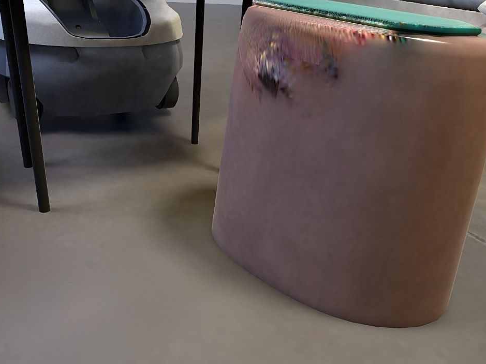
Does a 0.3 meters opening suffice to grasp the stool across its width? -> nope
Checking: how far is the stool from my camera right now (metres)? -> 0.664
